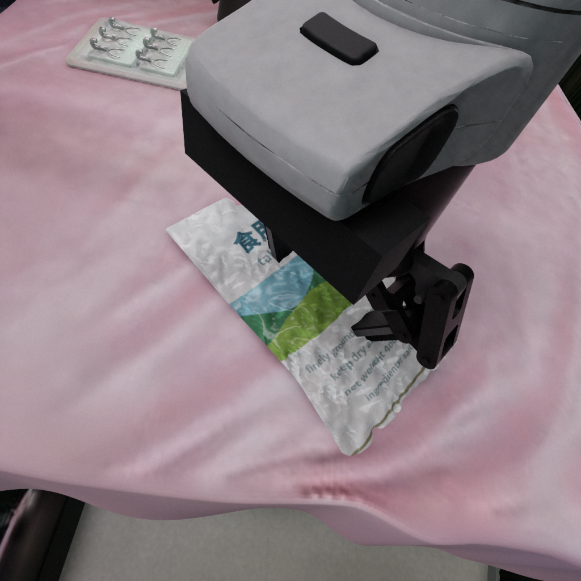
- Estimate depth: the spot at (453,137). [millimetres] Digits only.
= 106
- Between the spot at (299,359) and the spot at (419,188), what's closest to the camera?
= spot at (419,188)
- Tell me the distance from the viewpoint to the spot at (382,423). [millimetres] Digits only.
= 234
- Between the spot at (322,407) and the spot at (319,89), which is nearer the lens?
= spot at (319,89)
